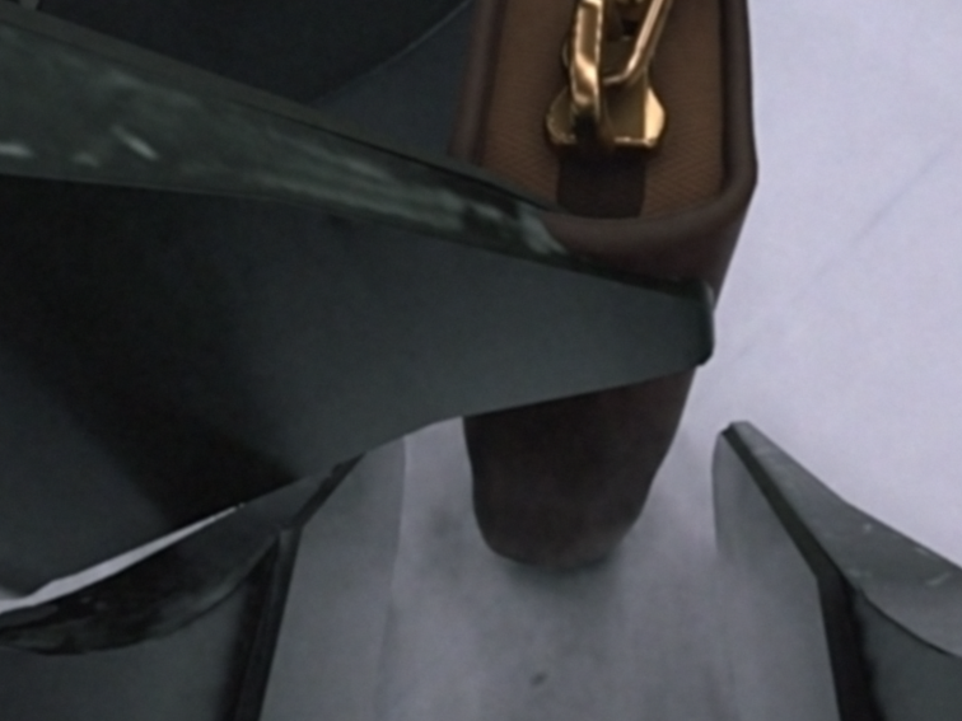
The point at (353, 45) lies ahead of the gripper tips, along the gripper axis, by 0.123 m.
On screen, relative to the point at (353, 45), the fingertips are lower.
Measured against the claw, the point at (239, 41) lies left.
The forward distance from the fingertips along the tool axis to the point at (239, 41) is 0.134 m.
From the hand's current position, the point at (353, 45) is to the left.
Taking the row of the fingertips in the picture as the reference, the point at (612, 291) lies above it.
